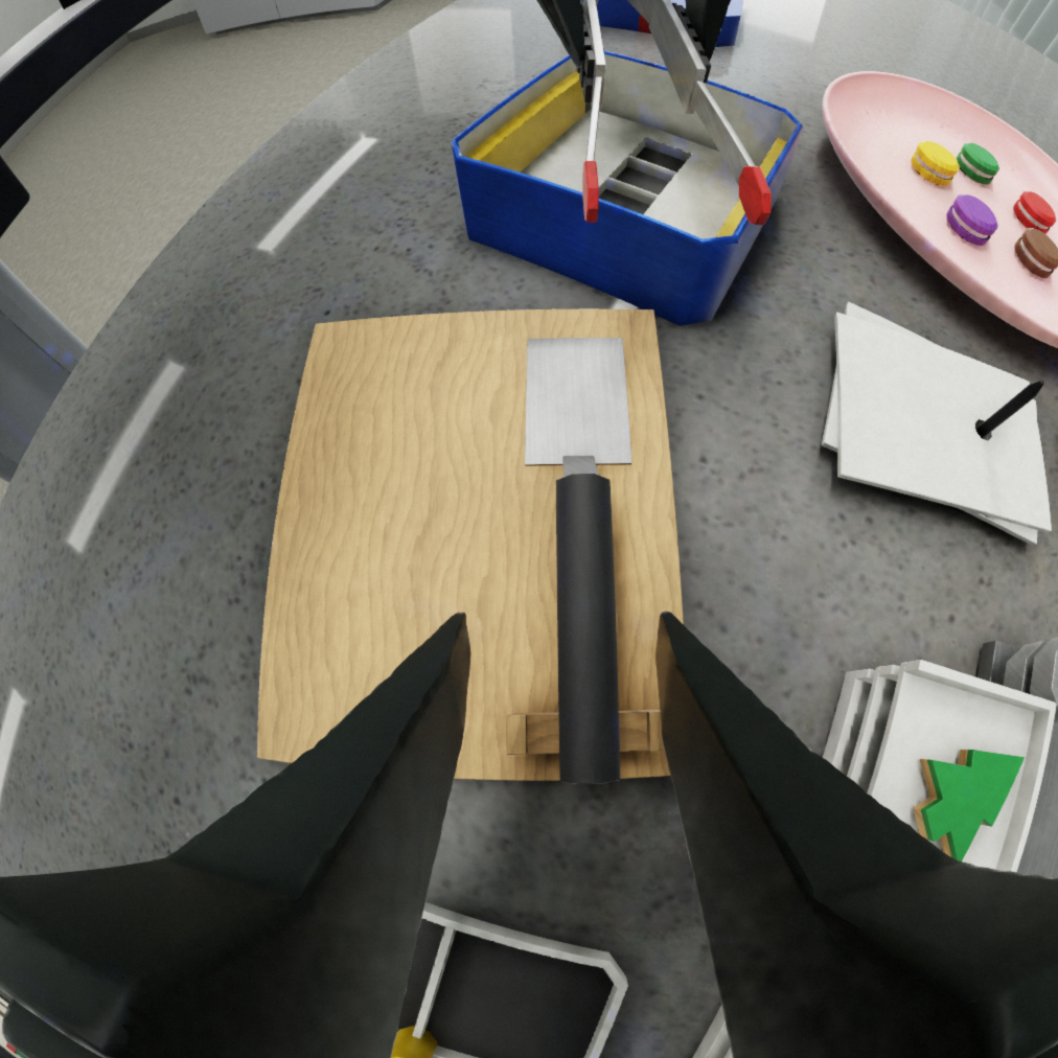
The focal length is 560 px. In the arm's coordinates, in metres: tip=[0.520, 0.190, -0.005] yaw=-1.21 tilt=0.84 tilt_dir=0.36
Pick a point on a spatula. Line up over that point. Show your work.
Spatula: pixel (582, 413)
Going straight down, the gripper lands at: (561, 654)
Offset right in the picture ≈ 0.007 m
Offset up in the picture ≈ 0.080 m
Picture right, in the arm's axes = (cos(yaw), sin(yaw)) = (cos(-1.21), sin(-1.21)) = (0.353, -0.936)
Picture up, in the arm's axes = (-sin(yaw), cos(yaw)) = (0.936, 0.353)
Move = offset right · picture right + offset up · picture up = 0.007 · (0.353, -0.936) + 0.080 · (0.936, 0.353) = (0.077, 0.022) m
Goal = tip + move = (0.520, 0.190) + (0.077, 0.022) = (0.597, 0.212) m
Distance to move = √(0.077² + 0.022²) = 0.080 m
Lined up already (within 0.02 m)? 0.080 ≥ 0.02, so no
